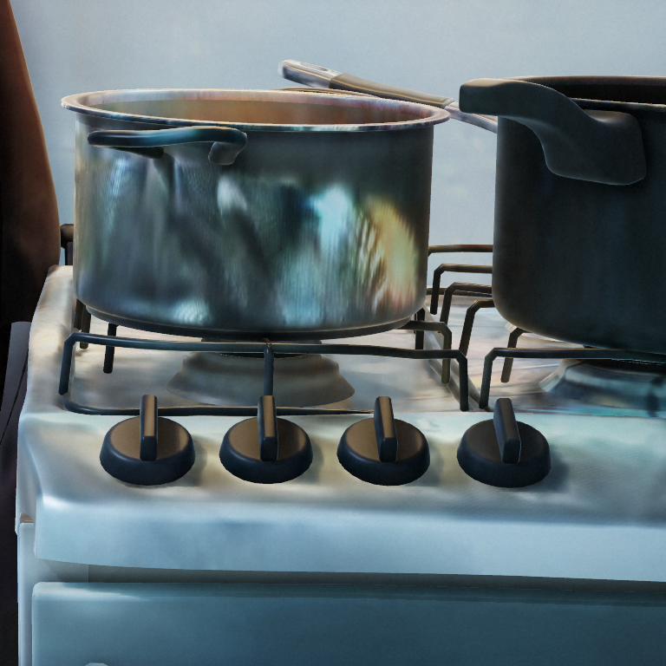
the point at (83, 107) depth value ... 1.31 m
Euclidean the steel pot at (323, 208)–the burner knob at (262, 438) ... 0.15 m
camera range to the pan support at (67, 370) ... 1.30 m
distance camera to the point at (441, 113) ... 1.36 m
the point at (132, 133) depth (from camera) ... 1.22 m
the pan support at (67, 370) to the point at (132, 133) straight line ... 0.15 m
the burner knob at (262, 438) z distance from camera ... 1.20 m
